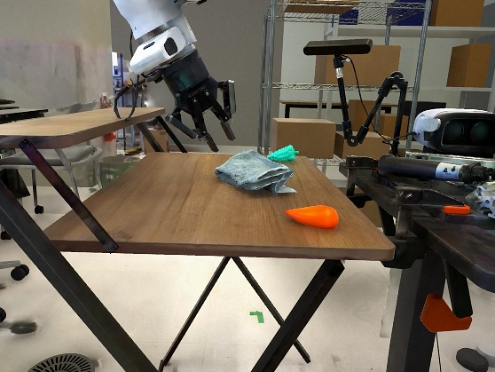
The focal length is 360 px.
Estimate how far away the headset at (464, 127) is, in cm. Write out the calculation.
Actual size ≈ 9.8 cm
Opposite edges: (463, 153), (465, 109)
Size in the image = sqrt((465 - 463)^2 + (153 - 109)^2) = 44 px
Distance = focal length * actual size / size in the image = 360 * 9.8 / 44 = 80.2 cm
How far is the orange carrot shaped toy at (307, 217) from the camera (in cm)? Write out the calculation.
Actual size ≈ 6.7 cm
Opposite edges: (290, 217), (337, 217)
Size in the image = 337 - 290 = 47 px
Distance = focal length * actual size / size in the image = 360 * 6.7 / 47 = 51.3 cm
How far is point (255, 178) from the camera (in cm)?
64.5
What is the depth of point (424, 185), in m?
0.692
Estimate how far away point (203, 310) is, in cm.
150.2
